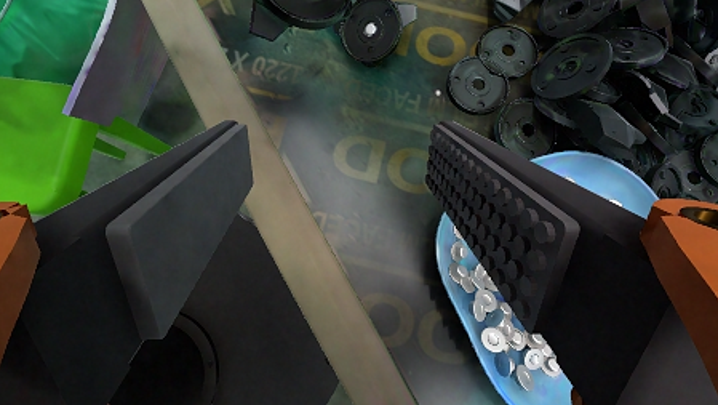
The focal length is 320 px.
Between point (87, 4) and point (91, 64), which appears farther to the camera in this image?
point (87, 4)

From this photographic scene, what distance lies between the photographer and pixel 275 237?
20.1 centimetres

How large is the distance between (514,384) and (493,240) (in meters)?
0.17

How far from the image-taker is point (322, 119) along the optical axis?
22.2cm

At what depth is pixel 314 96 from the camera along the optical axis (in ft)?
0.73

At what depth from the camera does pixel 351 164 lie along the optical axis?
0.716 ft

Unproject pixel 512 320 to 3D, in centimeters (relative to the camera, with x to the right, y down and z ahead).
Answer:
(9.4, 7.3, 20.7)

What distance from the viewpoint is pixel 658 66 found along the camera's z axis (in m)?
0.21

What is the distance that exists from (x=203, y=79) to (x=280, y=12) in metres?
0.12

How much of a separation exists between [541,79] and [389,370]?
211 millimetres

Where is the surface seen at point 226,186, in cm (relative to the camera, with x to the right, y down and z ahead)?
(-3.3, -0.4, 7.8)

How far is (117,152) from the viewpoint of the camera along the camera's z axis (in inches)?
34.33

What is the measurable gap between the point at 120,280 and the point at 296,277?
6.26 inches

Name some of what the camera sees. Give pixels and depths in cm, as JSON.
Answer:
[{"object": "silver inserts", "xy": [498, 335], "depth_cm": 18.6}, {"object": "dark grey cover", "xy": [714, 175], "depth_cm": 22.7}]

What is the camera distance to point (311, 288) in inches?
7.79

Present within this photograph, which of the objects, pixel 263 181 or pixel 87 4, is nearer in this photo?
pixel 263 181

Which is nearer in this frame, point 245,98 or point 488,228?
point 488,228

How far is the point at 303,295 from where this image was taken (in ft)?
0.65
